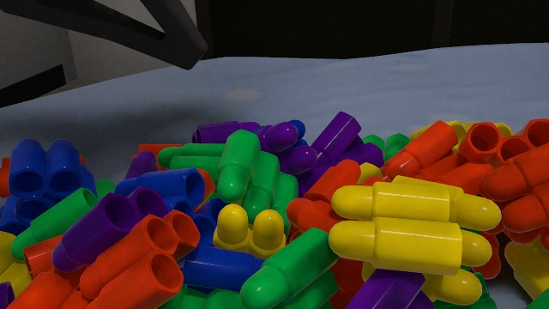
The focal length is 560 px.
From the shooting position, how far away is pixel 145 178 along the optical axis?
0.222 meters

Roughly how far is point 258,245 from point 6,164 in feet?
0.476

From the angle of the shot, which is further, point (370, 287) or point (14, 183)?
point (14, 183)

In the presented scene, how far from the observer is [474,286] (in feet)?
0.594

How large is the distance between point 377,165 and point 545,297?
4.72 inches

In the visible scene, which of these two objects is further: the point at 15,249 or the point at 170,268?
the point at 15,249

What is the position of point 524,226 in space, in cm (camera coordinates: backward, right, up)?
(-20.0, 8.9, -2.5)

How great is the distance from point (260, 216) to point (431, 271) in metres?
0.068

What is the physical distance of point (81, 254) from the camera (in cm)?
18.7

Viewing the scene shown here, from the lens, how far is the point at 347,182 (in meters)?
0.234

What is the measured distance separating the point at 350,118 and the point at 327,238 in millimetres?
103

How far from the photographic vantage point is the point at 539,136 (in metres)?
0.265

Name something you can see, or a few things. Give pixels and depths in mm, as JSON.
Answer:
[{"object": "blue block", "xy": [60, 169], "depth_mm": 230}, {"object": "yellow block", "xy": [414, 245], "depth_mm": 164}, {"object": "red-orange block", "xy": [147, 281], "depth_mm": 168}]

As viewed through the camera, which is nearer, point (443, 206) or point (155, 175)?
point (443, 206)

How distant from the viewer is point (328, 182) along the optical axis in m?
0.229

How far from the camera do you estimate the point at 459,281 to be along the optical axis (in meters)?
0.182

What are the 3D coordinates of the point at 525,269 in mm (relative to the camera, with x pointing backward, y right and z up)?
(-220, 99, -45)

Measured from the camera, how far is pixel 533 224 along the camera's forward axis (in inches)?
7.84
